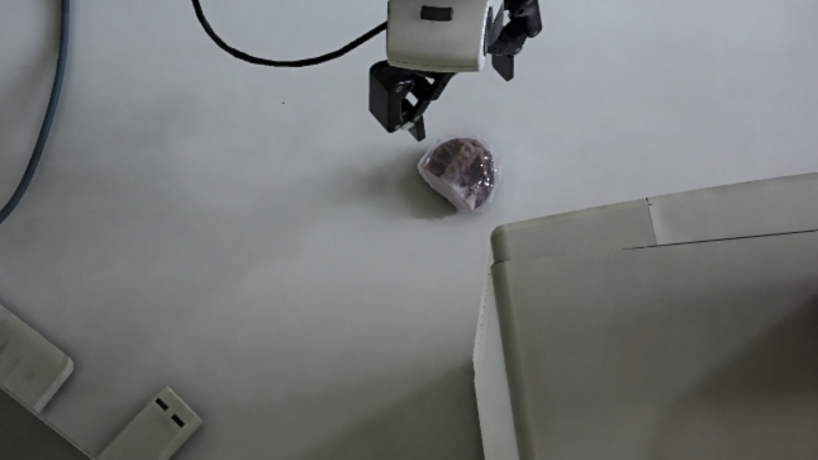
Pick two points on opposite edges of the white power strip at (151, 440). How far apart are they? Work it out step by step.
Physical span ≈ 4.4 cm
Endpoints: (130, 420), (169, 457)
Span in pixels = √((169 − 130)² + (457 − 420)²) = 54 px
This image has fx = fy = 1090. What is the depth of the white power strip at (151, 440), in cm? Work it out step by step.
Depth = focal length × physical span ÷ span in pixels = 1090 × 4.4 ÷ 54 = 88.8 cm
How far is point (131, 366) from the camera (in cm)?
94.7
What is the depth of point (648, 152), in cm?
100.3
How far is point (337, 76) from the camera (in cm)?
106.5
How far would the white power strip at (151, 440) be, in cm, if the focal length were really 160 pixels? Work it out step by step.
Depth = focal length × physical span ÷ span in pixels = 160 × 4.4 ÷ 54 = 13.0 cm
